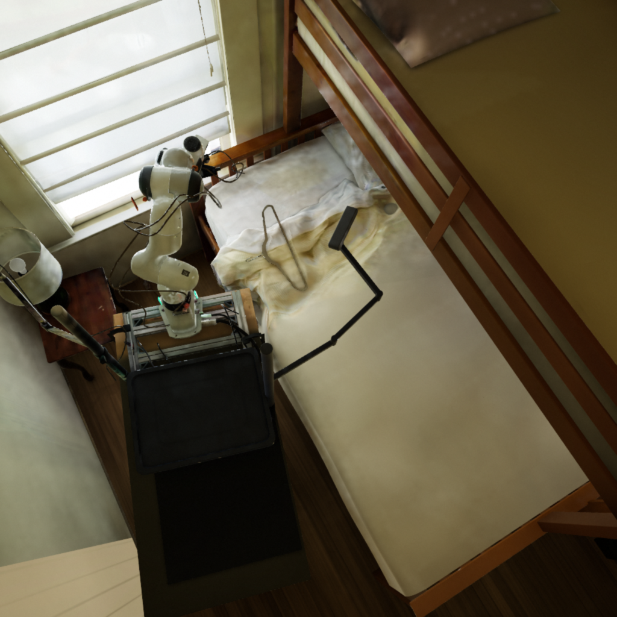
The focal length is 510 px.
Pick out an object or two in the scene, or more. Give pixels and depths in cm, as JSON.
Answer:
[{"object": "black rectangular tray", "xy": [236, 407], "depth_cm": 192.8}, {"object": "bunk bed", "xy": [572, 434], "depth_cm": 148.0}, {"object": "clothes hanger", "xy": [264, 251], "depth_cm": 231.2}]

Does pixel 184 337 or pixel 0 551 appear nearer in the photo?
pixel 0 551

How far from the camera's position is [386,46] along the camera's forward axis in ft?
5.526

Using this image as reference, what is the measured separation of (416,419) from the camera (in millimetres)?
2117

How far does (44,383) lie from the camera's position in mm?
2520

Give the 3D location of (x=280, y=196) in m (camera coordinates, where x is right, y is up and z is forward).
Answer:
(-0.138, 0.550, 2.501)

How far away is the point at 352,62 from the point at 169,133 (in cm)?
93.6

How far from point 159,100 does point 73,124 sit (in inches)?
13.78

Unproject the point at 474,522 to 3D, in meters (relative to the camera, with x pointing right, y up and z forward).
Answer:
(0.646, -0.834, 1.979)

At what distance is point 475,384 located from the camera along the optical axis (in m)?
2.178

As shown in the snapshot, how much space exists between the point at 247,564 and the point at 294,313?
3.394ft

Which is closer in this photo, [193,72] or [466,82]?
[466,82]

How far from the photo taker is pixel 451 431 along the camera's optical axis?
2.107 metres

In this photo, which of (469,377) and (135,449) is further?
(469,377)

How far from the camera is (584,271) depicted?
1.370 m

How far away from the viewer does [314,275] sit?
2376 millimetres

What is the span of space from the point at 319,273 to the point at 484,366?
2.773 ft

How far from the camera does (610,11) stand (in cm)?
175.5
